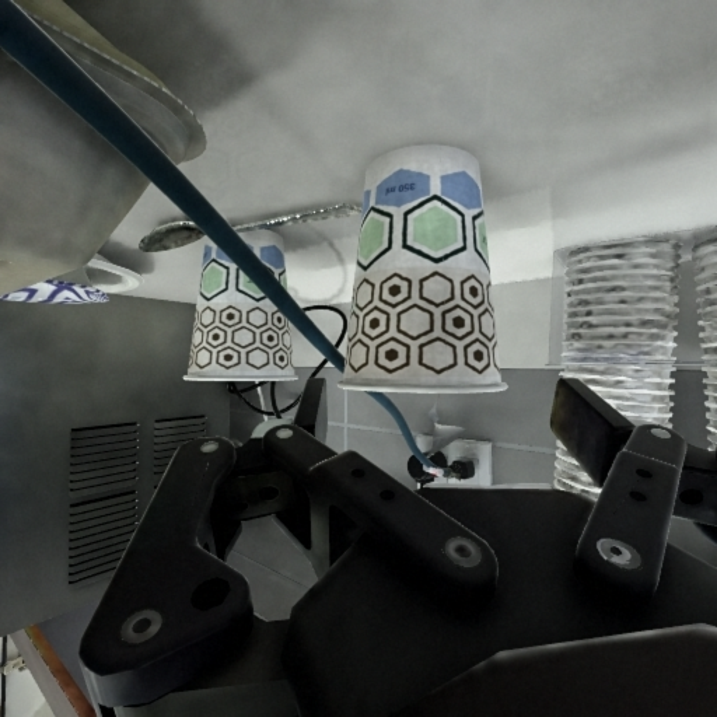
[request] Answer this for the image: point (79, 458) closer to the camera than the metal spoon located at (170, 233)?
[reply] No
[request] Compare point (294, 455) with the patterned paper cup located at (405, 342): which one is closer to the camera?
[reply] point (294, 455)
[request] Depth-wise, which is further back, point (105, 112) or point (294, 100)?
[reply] point (294, 100)
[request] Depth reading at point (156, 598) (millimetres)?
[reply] 66
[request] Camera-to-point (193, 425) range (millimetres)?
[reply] 721
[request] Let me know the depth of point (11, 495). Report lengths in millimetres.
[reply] 531
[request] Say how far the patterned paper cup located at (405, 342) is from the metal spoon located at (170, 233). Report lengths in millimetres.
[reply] 224
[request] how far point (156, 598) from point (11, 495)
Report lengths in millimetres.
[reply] 633
